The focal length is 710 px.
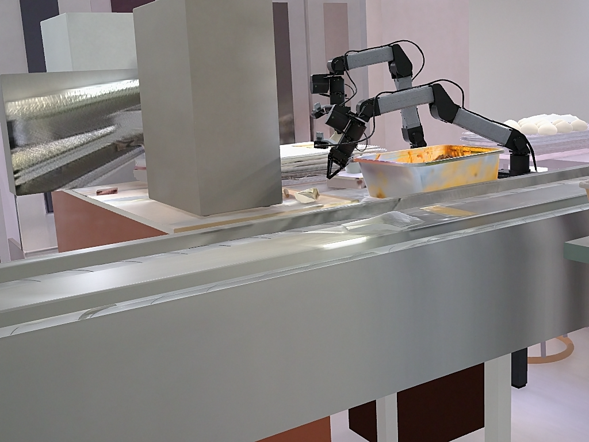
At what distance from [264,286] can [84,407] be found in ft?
1.084

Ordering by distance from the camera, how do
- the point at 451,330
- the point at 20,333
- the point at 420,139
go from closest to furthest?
the point at 20,333
the point at 451,330
the point at 420,139

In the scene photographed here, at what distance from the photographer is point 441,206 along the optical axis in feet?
5.731

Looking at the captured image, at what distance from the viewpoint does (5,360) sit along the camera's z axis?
951mm

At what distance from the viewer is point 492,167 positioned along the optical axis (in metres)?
2.106

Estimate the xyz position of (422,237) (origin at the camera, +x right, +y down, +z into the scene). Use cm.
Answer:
(27.8, 3.6, 154.9)

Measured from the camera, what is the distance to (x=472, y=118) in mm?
2298

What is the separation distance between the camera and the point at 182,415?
3.583ft

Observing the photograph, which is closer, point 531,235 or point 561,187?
point 531,235

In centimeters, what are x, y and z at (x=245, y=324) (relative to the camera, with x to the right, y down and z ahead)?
(-7.8, 16.3, 112.9)

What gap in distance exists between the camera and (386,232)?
150.4 cm

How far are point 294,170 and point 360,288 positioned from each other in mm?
1365

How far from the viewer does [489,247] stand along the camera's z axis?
4.622ft

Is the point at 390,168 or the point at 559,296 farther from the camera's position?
the point at 390,168

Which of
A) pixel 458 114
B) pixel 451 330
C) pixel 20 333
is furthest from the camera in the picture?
pixel 458 114

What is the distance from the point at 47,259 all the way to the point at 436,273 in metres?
0.765

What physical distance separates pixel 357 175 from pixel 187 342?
1.397 m

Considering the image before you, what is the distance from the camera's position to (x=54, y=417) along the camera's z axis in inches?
38.88

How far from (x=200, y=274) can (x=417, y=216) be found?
59.2cm

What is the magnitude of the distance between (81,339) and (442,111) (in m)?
1.563

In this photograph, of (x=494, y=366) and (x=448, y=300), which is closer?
(x=448, y=300)

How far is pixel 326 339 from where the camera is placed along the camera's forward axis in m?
1.218

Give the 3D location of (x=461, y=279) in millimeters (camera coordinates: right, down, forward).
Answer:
(320, 112, 1368)
